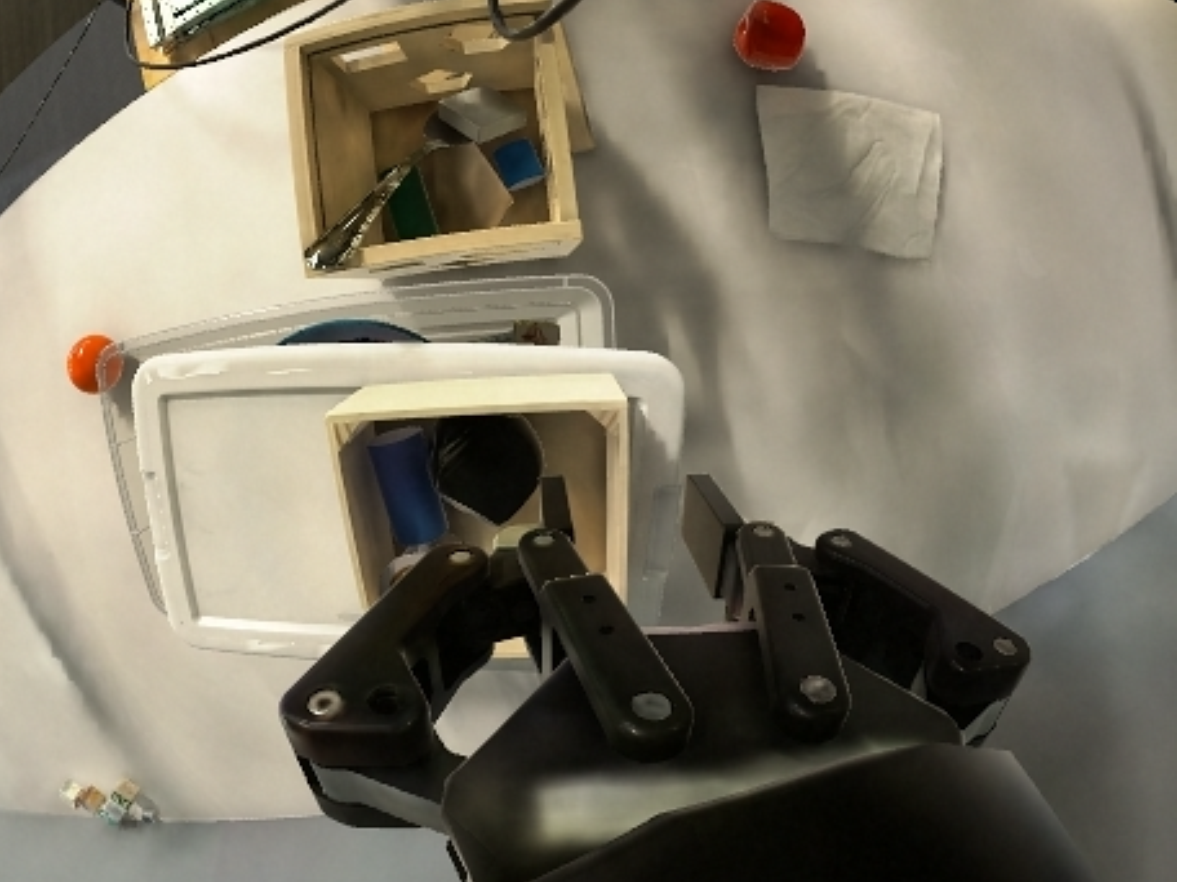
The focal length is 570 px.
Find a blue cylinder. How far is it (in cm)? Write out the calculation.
Pixel: (403, 468)
Endpoints: (392, 430), (423, 543)
Size in pixels = √((423 - 392)² + (543 - 430)²) = 117 px
Physical size ≈ 6.0 cm
Distance = focal length · physical size / size in pixels = 570 · 6.0 / 117 = 29.2 cm
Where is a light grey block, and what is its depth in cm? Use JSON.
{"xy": [476, 119], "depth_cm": 30.0}
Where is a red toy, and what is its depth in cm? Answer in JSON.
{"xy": [775, 32], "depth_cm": 28.7}
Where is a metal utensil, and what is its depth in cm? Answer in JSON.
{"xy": [329, 256], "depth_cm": 24.4}
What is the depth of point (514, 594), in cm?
11.9
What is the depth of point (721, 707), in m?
0.078
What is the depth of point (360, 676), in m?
0.083
